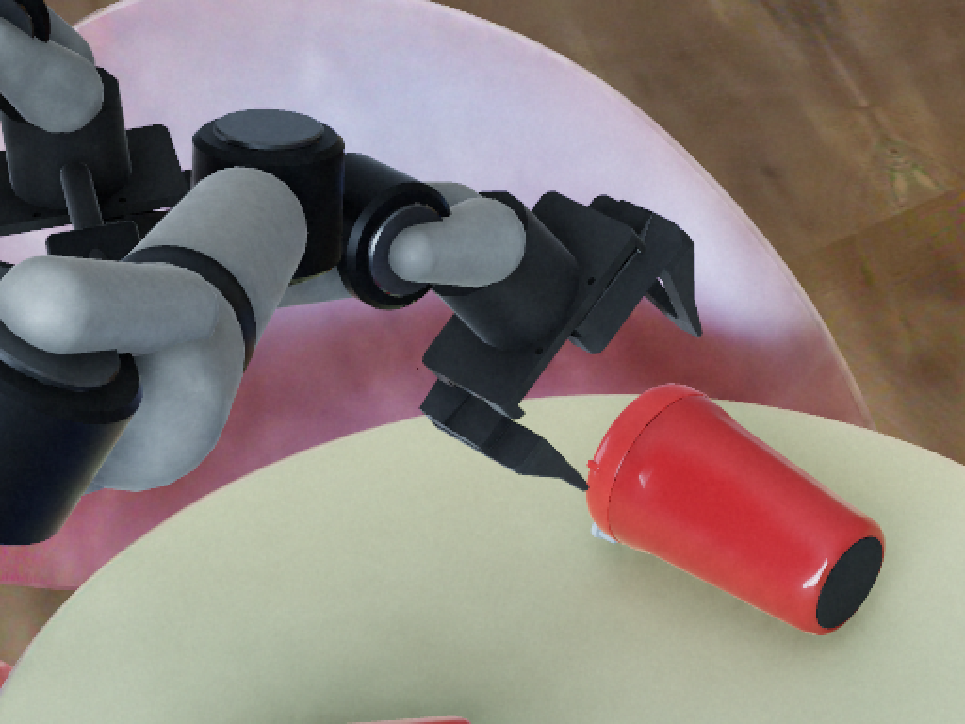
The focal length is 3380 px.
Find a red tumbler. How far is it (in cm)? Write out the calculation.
Pixel: (688, 493)
Endpoints: (631, 448), (862, 602)
Apparent size = √((862 - 631)² + (602 - 448)²) = 278 px
Actual size ≈ 13.8 cm
Depth = focal length × actual size / apparent size = 3380 × 13.8 / 278 = 167.8 cm
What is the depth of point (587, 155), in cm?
201.6
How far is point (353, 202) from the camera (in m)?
1.44
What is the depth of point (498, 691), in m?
1.66
